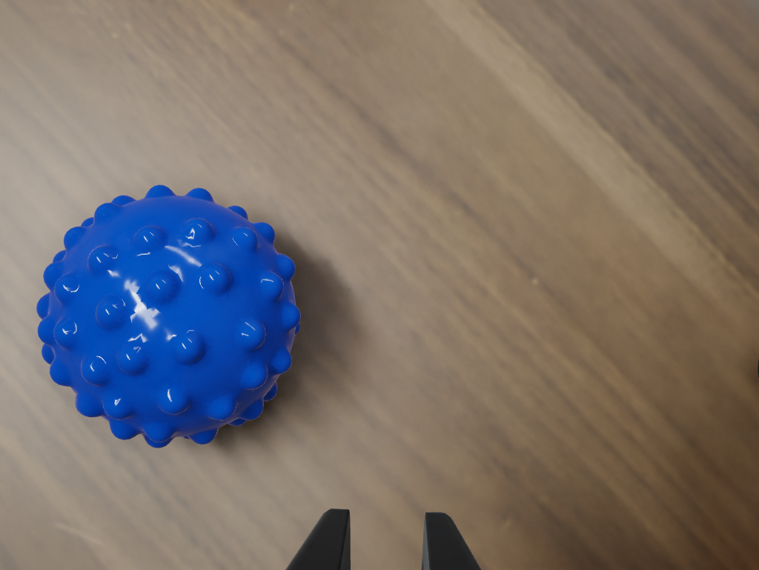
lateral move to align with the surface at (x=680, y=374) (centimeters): right: 8
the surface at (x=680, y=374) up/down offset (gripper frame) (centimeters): down: 5
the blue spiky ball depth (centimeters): 17
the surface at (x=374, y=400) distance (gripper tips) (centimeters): 12
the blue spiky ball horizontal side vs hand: left
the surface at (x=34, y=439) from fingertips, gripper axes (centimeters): left: 10, down: 6, forward: 9
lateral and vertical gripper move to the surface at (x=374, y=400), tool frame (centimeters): left: 1, down: 5
